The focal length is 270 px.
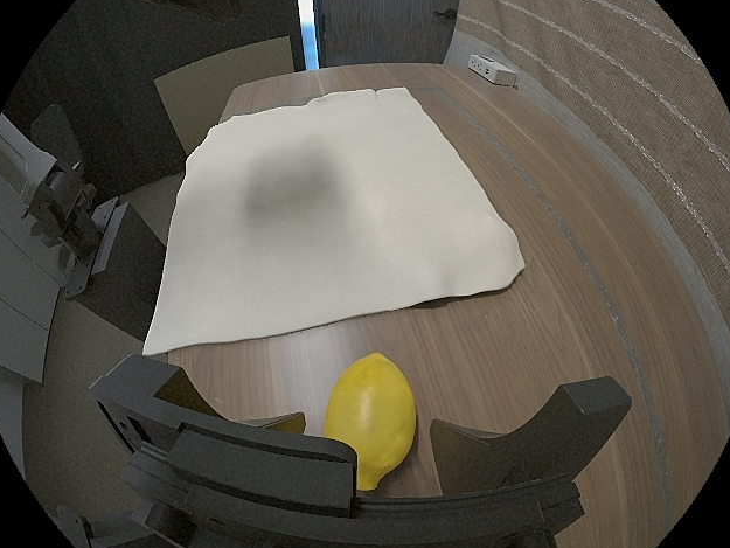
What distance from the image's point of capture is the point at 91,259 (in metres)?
0.267

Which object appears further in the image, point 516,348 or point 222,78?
point 222,78

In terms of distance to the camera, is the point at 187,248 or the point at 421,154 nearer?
the point at 187,248

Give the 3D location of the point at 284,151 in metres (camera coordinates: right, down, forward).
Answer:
(-0.115, -0.175, 0.354)

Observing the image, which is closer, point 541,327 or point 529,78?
point 541,327

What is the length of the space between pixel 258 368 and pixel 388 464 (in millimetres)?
130

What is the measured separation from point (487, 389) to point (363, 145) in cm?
33.6

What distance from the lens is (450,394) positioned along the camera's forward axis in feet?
0.641

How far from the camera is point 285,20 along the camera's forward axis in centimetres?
109.1

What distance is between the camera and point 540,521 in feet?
0.065

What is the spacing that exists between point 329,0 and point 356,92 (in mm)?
1463

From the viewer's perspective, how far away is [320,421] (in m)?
0.186

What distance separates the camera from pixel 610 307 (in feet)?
0.742

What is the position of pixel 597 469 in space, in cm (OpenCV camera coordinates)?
(21.6, 18.1, 14.2)

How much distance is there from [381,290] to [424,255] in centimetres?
5.1

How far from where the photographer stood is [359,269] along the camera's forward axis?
252 mm

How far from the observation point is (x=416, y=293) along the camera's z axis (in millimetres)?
231
